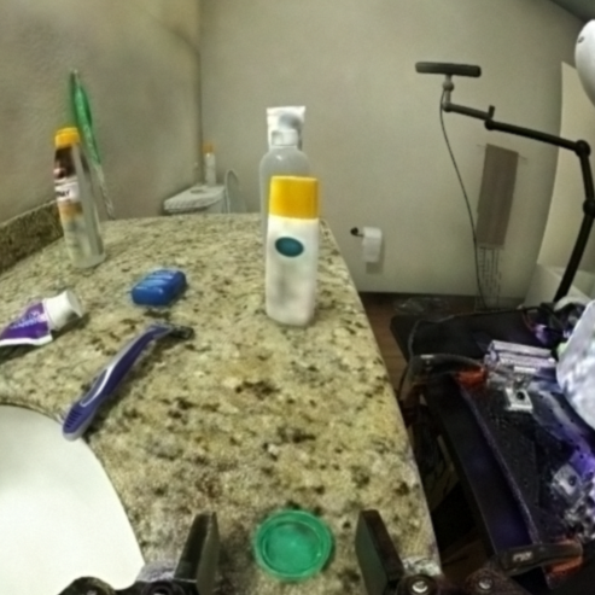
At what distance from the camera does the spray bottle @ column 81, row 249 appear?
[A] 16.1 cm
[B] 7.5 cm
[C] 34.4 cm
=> C
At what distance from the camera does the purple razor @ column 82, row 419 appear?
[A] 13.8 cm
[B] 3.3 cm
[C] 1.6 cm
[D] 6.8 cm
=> A
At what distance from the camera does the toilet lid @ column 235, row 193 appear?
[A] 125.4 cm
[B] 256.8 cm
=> A
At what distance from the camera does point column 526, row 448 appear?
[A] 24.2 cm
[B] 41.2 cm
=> A
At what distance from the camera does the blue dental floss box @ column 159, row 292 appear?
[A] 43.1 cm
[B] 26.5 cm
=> B
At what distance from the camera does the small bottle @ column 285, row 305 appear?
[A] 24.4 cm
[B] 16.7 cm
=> A
